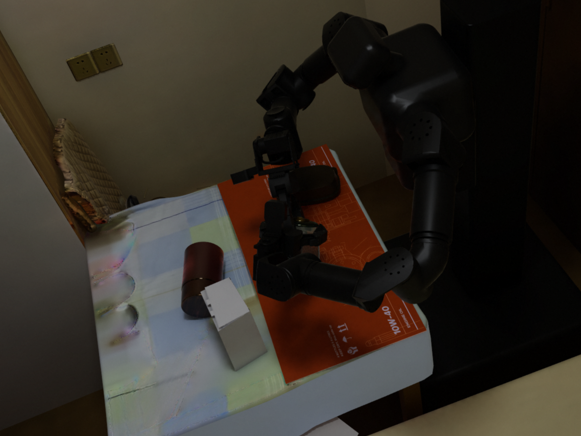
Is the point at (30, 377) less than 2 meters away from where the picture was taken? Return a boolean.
False

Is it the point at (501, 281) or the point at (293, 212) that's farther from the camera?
The point at (501, 281)

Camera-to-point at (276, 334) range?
About 1.83 meters

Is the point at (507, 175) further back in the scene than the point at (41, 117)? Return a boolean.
False

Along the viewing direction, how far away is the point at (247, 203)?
About 2.17 meters

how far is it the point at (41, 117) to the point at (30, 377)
About 0.92 meters

